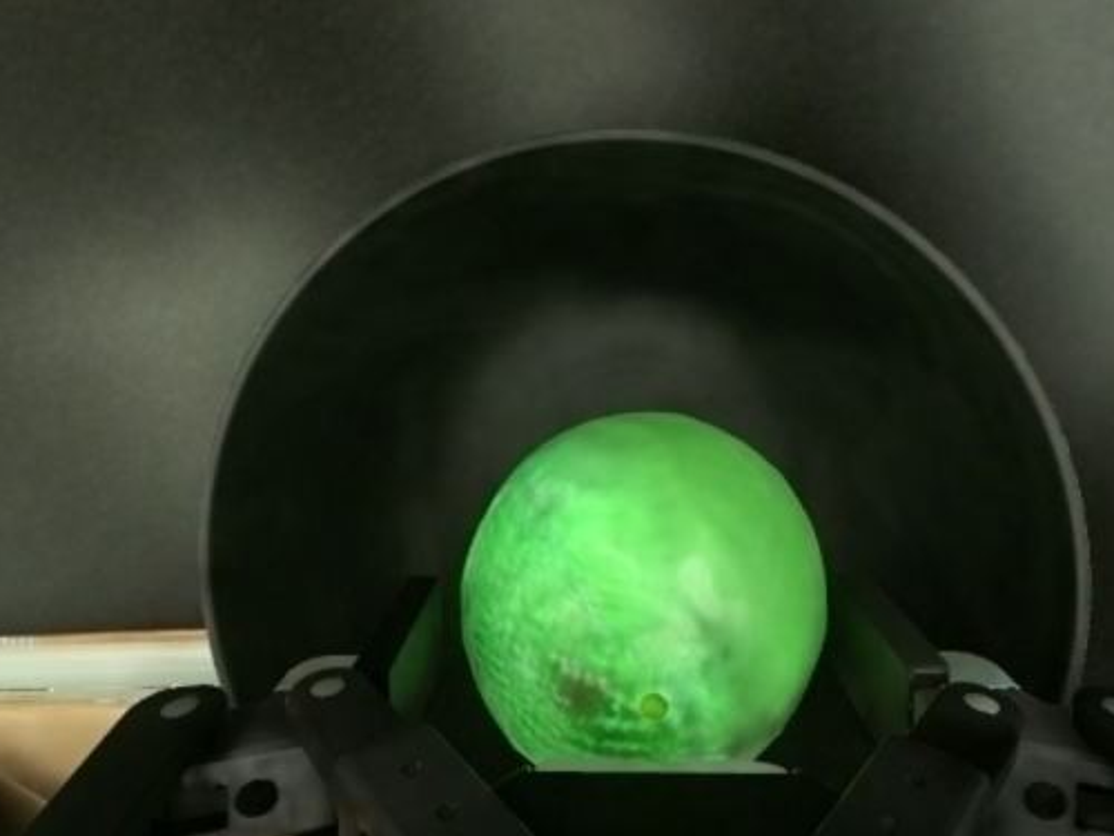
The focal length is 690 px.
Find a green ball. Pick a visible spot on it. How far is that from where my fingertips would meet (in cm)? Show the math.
Where the fingertips would meet: at (636, 592), depth ≈ 16.6 cm
Green ball: at (685, 551), depth ≈ 12.1 cm
Ahead = object depth − fingertip depth = 12.1 − 16.6 = -4.5 cm
Right of the fingertips ≈ 0.6 cm
Down from the fingertips ≈ -2.3 cm
Straight-line distance = √(ahead² + right² + down²) = √((-4.5)² + 0.6² + (-2.3)²) = 5.1 cm
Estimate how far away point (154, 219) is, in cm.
21.1
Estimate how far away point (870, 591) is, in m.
0.142
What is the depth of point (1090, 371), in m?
0.181
